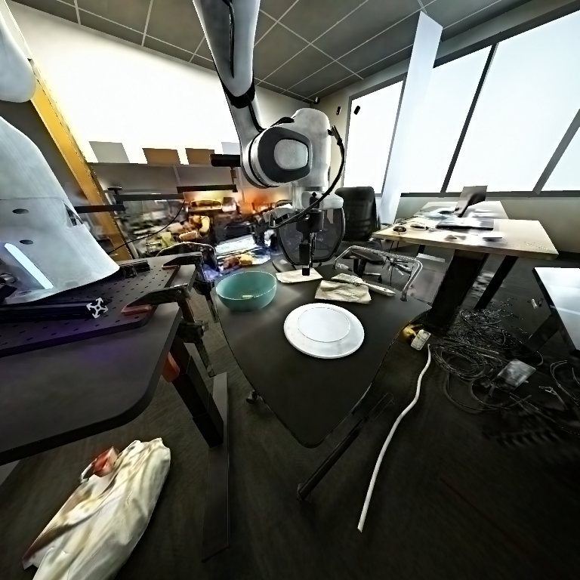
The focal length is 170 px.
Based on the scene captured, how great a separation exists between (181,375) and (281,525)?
0.625m

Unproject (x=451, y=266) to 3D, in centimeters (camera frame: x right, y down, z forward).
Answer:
(105.9, -15.6, 113.8)

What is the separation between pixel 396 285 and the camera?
197.6 centimetres

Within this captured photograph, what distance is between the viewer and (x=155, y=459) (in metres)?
0.681

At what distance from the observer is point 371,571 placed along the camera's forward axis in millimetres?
513

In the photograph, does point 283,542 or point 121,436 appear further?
point 121,436

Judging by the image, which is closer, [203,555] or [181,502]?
[203,555]

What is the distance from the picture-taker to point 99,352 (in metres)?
0.234

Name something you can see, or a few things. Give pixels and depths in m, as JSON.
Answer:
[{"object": "white plate", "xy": [313, 329], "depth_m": 0.403}, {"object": "white plastic bag", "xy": [127, 483], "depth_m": 0.624}, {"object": "paint brush", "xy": [355, 281], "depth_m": 0.599}, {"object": "crumpled beige paper", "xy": [337, 293], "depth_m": 0.539}, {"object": "desk", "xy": [507, 242], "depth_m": 0.835}, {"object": "table", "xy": [319, 473], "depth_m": 0.626}]

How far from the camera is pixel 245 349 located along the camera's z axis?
375 millimetres

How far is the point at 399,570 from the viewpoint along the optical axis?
1.680ft

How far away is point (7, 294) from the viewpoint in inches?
10.35

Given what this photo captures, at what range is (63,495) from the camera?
66.5 cm

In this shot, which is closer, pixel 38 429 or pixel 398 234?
pixel 38 429

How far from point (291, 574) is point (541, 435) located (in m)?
1.160

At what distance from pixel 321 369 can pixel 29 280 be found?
0.506 m

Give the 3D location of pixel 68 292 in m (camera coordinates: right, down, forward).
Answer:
(-0.472, 0.006, 0.369)

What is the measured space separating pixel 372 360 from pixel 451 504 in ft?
2.603
